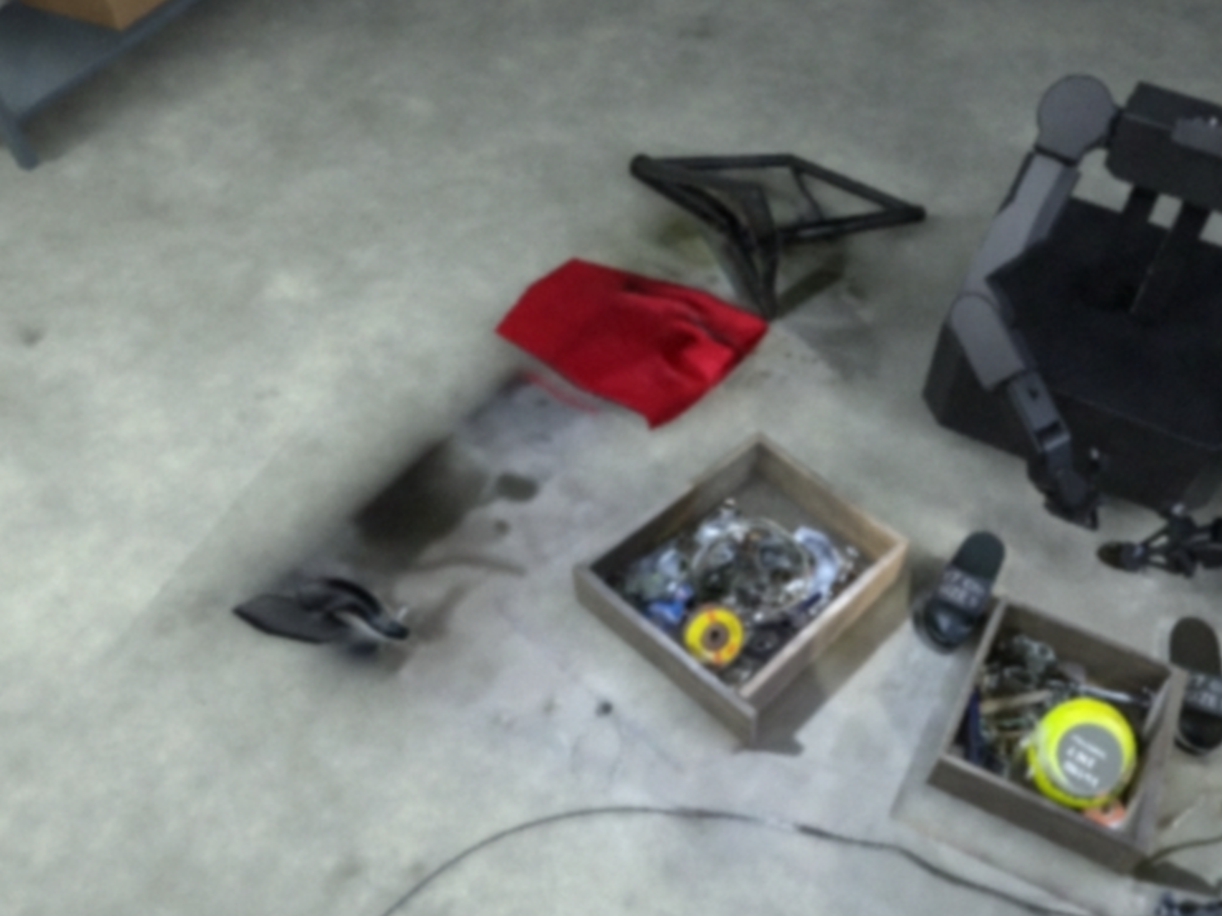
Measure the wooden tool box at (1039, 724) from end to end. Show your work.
Real size ≈ 33.4 cm
Opposite edges: (961, 692), (1163, 776)
Apparent size = √((1163 − 961)² + (776 − 692)²) = 219 px
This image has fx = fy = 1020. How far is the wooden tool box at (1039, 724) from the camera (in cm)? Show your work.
Depth = focal length × real size / apparent size = 1020 × 33.4 / 219 = 155.6 cm
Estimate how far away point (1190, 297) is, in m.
2.088
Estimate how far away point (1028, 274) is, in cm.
210.0
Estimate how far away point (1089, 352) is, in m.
1.969
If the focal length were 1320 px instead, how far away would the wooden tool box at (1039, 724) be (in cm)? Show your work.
Depth = focal length × real size / apparent size = 1320 × 33.4 / 219 = 201.3 cm
